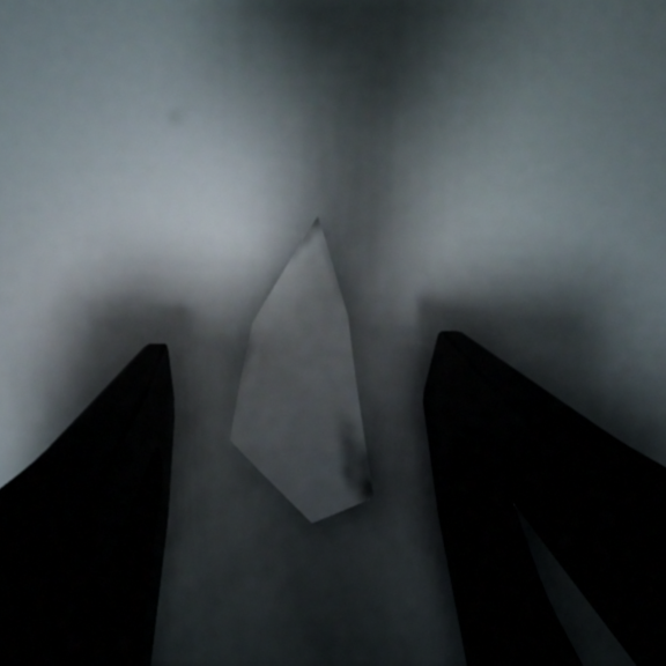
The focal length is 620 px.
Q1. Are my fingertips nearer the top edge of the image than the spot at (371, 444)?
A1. Yes

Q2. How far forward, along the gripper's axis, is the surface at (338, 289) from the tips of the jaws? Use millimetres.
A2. Approx. 16 mm

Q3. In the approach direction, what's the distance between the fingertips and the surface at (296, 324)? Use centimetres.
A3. Approx. 1.1 cm

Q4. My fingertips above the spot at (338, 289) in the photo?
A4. No

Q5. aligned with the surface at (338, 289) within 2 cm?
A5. Yes

